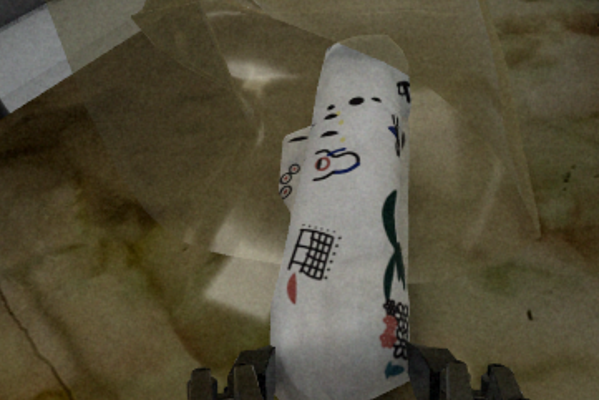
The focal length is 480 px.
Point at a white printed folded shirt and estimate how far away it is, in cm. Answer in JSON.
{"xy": [357, 203], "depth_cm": 24.9}
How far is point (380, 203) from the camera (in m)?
0.247
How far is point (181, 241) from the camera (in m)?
0.342
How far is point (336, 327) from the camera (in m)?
0.204
